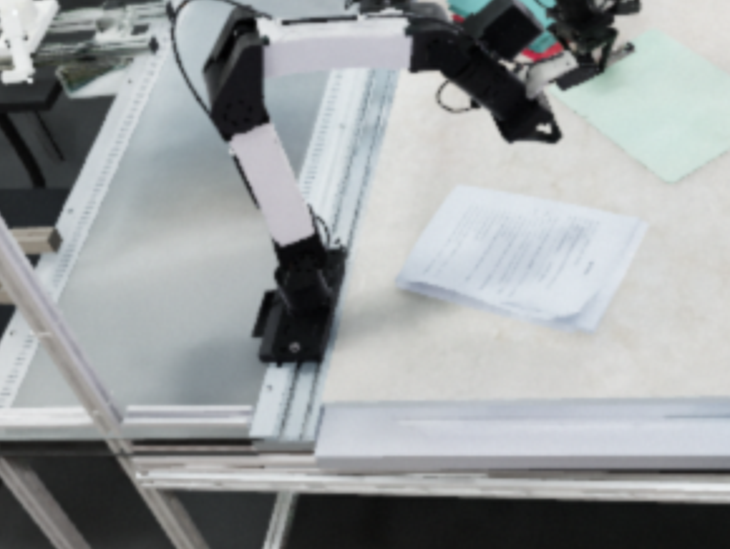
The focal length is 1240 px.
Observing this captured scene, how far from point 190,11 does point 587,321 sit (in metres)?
1.159

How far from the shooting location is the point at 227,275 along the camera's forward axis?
1863 mm

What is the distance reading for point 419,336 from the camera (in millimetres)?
1685

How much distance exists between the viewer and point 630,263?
5.512ft

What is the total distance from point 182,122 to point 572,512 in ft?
3.325

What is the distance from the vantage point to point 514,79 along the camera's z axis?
1556 millimetres

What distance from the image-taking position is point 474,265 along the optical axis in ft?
5.709

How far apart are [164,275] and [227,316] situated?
0.153 meters

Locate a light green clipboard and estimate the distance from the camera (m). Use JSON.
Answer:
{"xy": [660, 112], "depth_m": 1.867}

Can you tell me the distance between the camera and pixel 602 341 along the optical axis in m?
1.601

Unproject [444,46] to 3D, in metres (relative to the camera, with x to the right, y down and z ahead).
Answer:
(0.095, -0.272, 1.466)

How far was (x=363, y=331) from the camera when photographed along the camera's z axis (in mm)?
1717

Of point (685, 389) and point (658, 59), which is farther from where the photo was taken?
point (658, 59)

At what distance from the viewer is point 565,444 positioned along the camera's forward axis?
152.7 cm

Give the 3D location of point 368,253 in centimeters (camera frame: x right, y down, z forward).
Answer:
(0.6, -3.2, 182.0)

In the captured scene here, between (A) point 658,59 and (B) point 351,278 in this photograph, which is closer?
(B) point 351,278

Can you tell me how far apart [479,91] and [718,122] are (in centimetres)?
47.6

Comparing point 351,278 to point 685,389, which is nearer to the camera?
point 685,389
